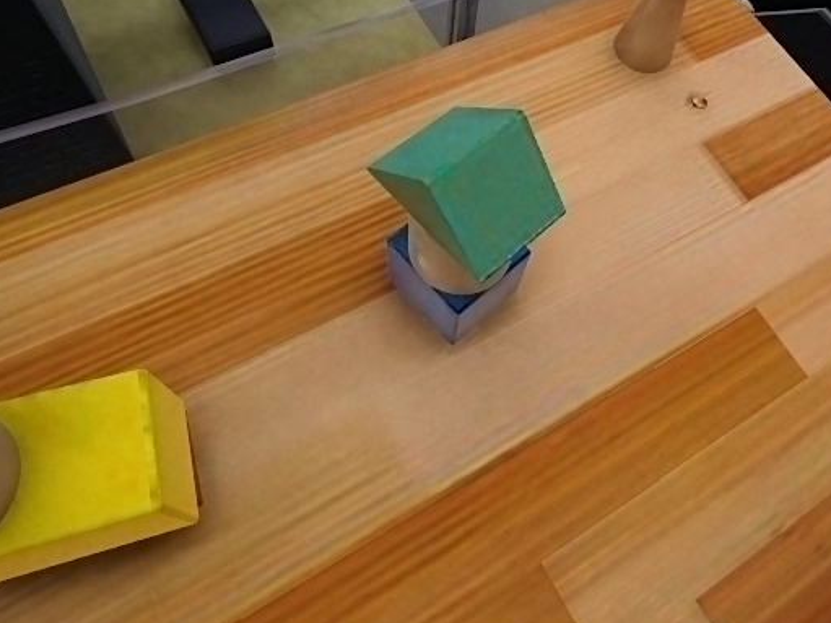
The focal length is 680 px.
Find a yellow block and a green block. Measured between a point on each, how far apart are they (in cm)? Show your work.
Yellow block: pixel (91, 501), depth ≈ 12.5 cm
Green block: pixel (483, 204), depth ≈ 14.9 cm
Difference across the image ≈ 9.0 cm
Depth difference = 14.9 - 12.5 = 2.4 cm
Straight-line distance = √(difference across the image² + depth difference²) = √(9.0² + 2.4²) = 9.3 cm
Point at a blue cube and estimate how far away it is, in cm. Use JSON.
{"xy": [438, 313], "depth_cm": 19.5}
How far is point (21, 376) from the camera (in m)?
0.186
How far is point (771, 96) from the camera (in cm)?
27.2
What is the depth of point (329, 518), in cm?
18.2
